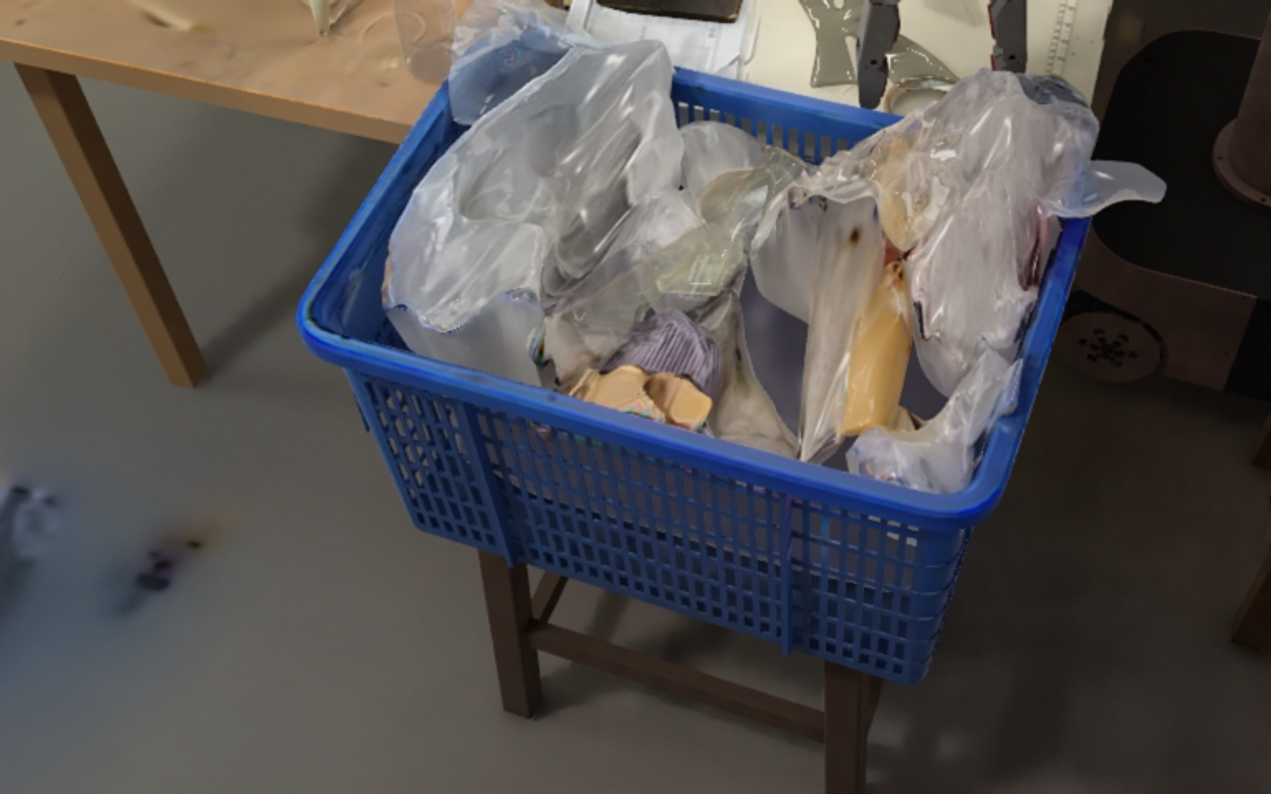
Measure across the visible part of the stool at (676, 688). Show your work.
Real size ≈ 44.8 cm
Endpoints: (490, 629), (866, 750)
Size in pixels = √((866 − 490)² + (750 − 629)²) = 395 px
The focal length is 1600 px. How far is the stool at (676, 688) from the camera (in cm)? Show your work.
Distance from the camera = focal length × real size ÷ size in pixels = 1600 × 44.8 ÷ 395 = 181.5 cm
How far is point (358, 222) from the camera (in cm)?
139.6
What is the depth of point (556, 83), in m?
1.477
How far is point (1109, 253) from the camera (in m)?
2.058
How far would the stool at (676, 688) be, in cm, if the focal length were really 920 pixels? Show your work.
Distance from the camera = focal length × real size ÷ size in pixels = 920 × 44.8 ÷ 395 = 104.3 cm
